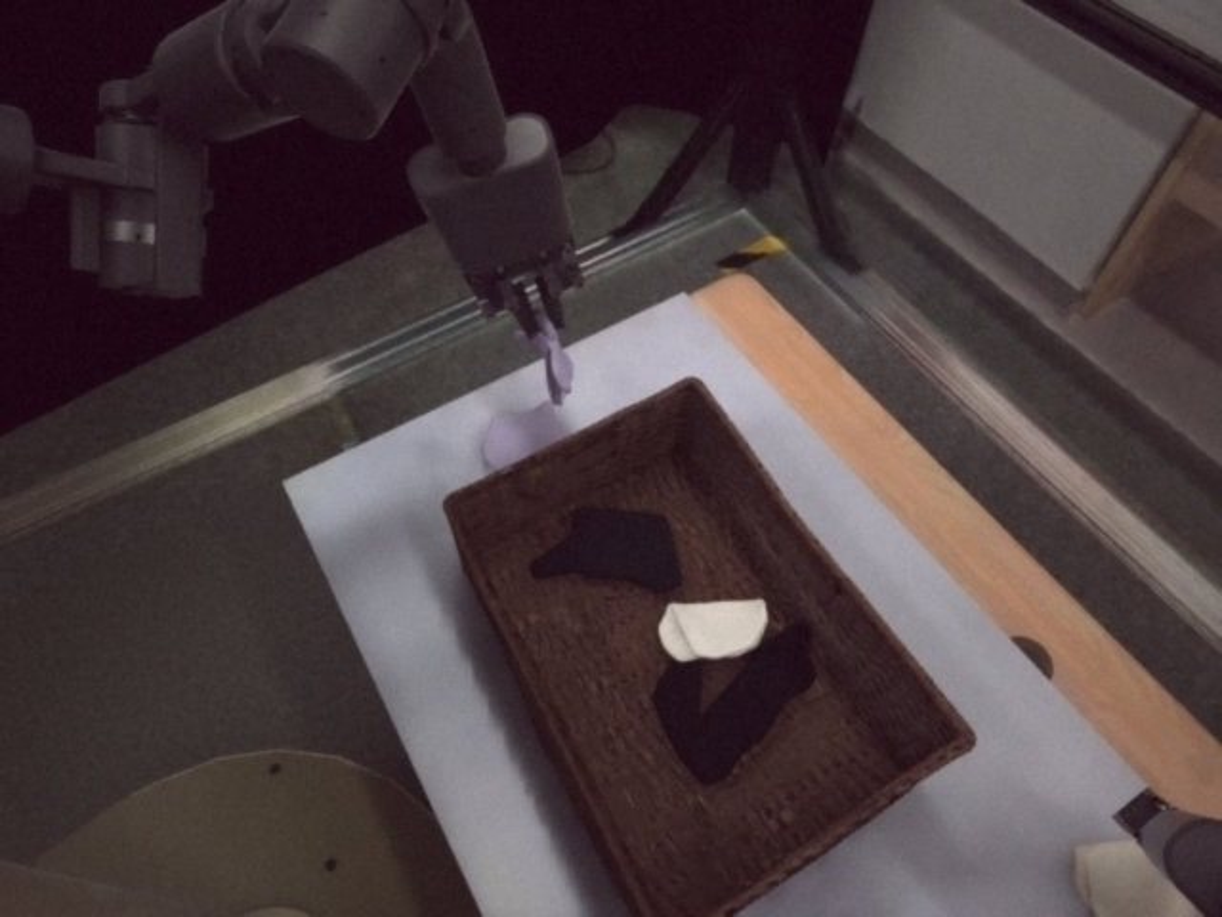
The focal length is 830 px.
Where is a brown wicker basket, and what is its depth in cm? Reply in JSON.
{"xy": [863, 730], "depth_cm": 70.8}
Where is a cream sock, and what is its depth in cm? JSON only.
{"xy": [707, 639], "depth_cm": 73.2}
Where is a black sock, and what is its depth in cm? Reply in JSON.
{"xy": [604, 533], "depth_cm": 79.8}
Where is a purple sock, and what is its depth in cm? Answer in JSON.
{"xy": [556, 358], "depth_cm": 73.5}
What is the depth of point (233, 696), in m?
1.363
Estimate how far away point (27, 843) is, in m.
1.245
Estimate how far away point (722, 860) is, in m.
0.656
